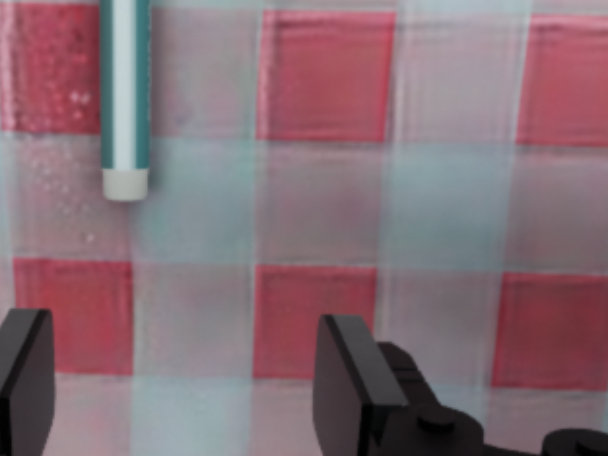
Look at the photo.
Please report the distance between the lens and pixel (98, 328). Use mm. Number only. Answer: 297
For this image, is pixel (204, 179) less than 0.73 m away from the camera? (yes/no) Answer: yes
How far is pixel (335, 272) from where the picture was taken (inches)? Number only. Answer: 11.9
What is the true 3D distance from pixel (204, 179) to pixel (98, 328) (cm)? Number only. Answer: 6.3
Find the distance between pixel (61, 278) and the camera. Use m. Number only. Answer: 0.292
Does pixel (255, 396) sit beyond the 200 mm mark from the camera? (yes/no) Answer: yes
